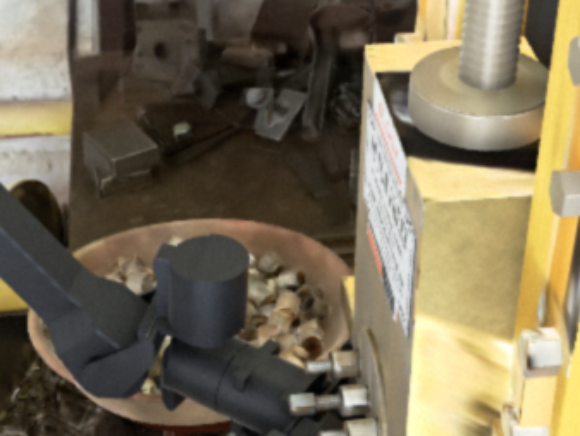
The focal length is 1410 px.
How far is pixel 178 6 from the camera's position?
2.10m

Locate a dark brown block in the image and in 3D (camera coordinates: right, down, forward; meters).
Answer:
(284, 43), at (-0.008, -0.274, 2.246)

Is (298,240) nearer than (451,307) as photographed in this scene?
No

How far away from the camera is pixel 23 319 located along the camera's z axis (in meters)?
2.23

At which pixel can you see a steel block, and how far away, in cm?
(123, 150), 196.8 cm

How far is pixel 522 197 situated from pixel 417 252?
6.5 cm

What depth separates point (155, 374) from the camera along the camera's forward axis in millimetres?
1507

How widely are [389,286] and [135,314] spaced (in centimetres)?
26.9

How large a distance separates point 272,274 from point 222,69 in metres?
0.61

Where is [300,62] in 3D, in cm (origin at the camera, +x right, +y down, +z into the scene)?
(1.7, -24.8, 227.9)

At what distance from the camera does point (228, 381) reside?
40.15 inches

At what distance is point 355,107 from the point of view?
83.62 inches

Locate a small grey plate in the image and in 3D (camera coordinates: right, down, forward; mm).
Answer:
(257, 116), at (-48, -147, 2062)

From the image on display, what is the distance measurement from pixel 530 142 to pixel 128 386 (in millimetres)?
387

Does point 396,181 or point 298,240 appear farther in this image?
point 298,240

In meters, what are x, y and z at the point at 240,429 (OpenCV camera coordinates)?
(-0.037, 0.156, 1.037)

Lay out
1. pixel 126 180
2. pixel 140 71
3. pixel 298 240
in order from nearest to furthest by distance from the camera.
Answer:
pixel 298 240 → pixel 126 180 → pixel 140 71

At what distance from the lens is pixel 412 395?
2.715 feet

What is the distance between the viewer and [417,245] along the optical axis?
0.77 m

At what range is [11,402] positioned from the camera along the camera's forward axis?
2.25 meters
